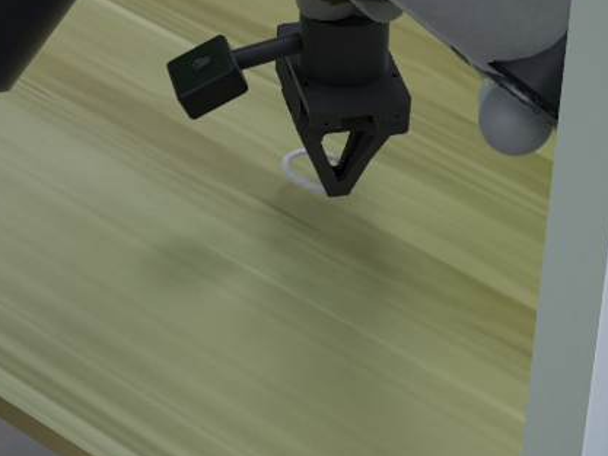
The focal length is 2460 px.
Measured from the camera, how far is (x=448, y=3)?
42.80 inches

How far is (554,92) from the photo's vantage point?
1.105 m

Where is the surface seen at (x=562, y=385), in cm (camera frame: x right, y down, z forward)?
(9.1, 5.6, 86.9)

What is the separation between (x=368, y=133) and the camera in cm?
155.7

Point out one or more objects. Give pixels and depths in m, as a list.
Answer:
- white plastic ring (308, 184): 1.610 m

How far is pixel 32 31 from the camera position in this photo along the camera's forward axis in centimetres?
103.1

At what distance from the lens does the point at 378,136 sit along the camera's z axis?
1.563m

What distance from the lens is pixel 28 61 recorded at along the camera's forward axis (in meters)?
1.047

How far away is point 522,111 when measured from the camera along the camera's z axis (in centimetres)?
113.2

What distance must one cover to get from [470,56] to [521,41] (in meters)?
0.029

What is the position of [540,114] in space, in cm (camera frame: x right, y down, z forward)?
(10.8, -5.2, 111.9)

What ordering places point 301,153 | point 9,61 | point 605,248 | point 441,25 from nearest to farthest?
point 605,248, point 9,61, point 441,25, point 301,153

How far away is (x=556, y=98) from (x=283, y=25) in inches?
19.57

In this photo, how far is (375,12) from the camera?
141.3 centimetres

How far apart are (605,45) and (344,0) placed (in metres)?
0.681

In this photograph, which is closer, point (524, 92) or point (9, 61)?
point (9, 61)

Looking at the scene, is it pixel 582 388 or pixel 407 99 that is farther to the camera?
pixel 407 99

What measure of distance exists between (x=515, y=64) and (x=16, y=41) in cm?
23.0
